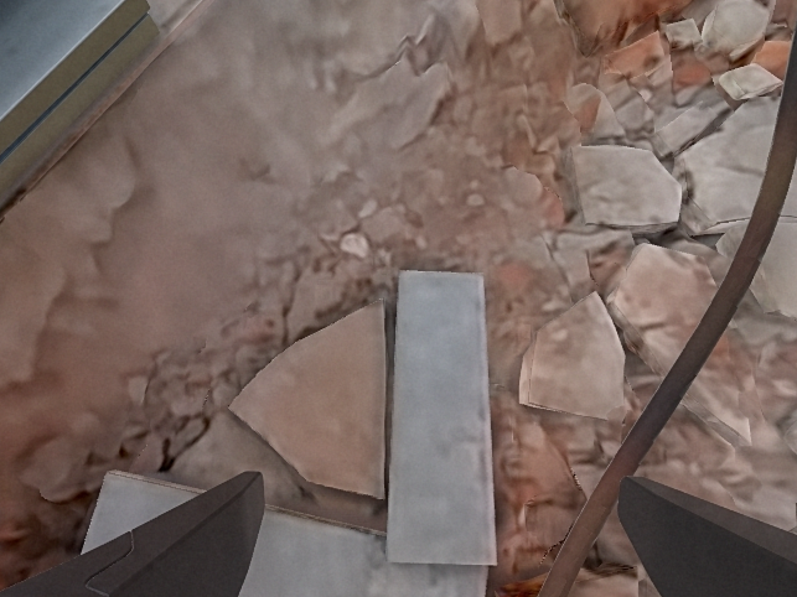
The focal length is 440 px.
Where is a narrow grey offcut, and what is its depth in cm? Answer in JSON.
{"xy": [436, 383], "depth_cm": 15.0}
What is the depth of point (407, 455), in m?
0.145
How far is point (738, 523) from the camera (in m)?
0.073
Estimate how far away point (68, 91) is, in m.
0.135
